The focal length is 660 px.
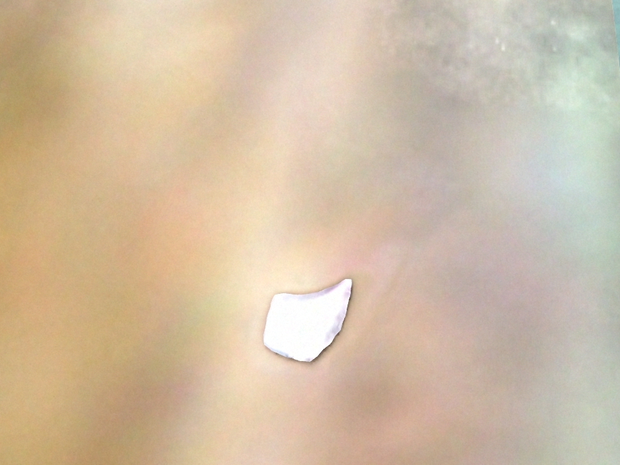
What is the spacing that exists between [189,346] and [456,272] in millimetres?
353

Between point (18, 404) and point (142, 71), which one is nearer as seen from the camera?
point (18, 404)

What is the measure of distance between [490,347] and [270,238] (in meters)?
0.313

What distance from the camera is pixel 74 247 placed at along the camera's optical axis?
875mm

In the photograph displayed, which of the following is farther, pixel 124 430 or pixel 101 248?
pixel 101 248

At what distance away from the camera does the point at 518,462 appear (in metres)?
0.754

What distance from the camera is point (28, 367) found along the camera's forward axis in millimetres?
809

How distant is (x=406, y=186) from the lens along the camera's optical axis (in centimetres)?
90.4

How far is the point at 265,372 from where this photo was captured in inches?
31.56

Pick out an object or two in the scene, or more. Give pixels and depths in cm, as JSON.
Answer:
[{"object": "small white scrap", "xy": [303, 330], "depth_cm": 81.3}]

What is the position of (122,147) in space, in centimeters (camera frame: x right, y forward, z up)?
(-26.7, 93.7, 12.1)

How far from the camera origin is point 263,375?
800mm

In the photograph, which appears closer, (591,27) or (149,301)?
(149,301)

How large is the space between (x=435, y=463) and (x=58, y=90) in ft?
2.432

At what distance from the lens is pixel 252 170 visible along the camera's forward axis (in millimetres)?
919

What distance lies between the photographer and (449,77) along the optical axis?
97.9 cm

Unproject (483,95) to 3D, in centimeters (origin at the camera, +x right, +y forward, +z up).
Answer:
(25.5, 96.4, 20.1)

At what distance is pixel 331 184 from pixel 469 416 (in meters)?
0.351
